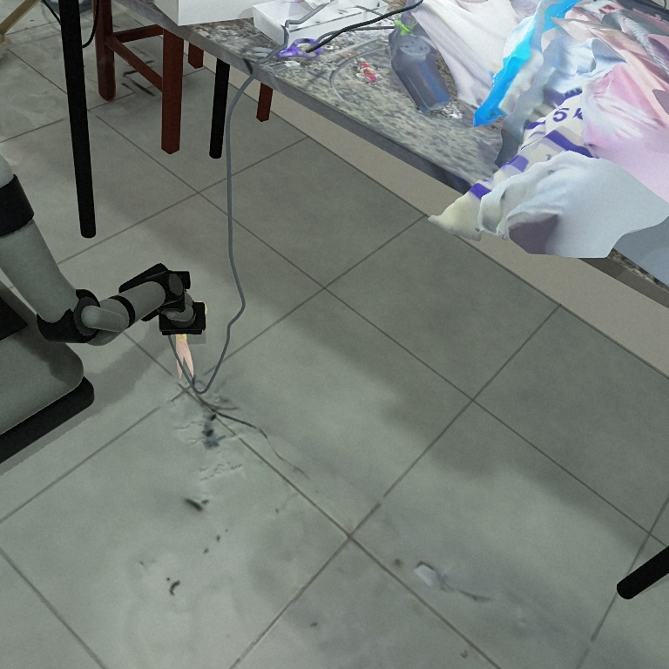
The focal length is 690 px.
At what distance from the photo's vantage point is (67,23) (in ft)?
4.463

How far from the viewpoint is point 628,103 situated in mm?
795

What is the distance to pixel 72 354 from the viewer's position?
132.3cm

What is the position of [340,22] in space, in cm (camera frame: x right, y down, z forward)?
(0.8, -45.6, 101.1)

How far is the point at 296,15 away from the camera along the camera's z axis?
1.042m

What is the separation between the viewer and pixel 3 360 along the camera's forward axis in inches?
50.17

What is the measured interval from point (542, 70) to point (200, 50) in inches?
69.14

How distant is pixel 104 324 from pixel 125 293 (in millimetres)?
143

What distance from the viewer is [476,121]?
2.963 feet

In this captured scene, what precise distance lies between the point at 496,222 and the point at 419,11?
0.339 metres

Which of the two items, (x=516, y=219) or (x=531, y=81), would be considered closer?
(x=516, y=219)

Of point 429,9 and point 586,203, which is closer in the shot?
point 586,203

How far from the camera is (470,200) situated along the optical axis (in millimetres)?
834

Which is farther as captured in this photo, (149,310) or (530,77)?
(149,310)

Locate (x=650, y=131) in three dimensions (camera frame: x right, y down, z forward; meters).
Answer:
(0.358, -0.230, 0.784)

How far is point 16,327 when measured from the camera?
131.9 centimetres

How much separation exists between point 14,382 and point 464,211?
0.875m

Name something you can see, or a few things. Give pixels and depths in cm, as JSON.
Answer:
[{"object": "blue plastic packet", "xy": [523, 57], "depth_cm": 89.4}, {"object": "purple handled scissors", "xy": [282, 53], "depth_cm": 94.4}, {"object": "dark cord", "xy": [328, 39], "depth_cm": 86.0}, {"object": "wooden chair", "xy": [104, 54], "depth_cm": 207.8}]
